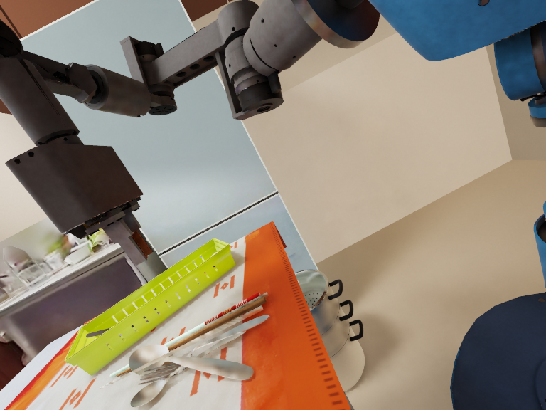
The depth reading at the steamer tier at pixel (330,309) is eighty-three centimetres.
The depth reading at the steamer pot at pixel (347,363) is eighty-six centimetres.
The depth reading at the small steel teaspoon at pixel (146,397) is twenty-seven centimetres.
